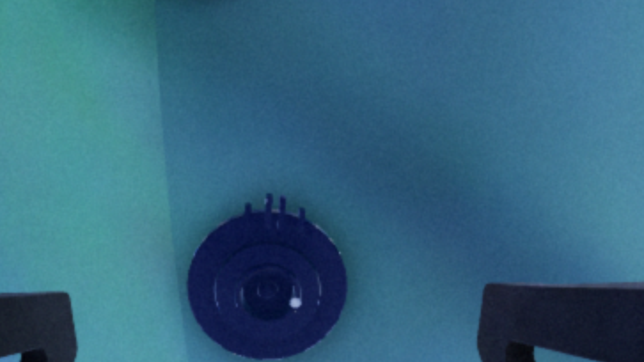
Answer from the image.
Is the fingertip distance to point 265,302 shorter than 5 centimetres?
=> nope
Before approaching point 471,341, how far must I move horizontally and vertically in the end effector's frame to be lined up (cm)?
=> right by 7.4 centimetres; down by 5.4 centimetres
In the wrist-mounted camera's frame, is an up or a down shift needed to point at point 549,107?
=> up
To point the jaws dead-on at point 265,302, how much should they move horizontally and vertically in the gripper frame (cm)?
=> left by 0.5 centimetres; down by 3.0 centimetres
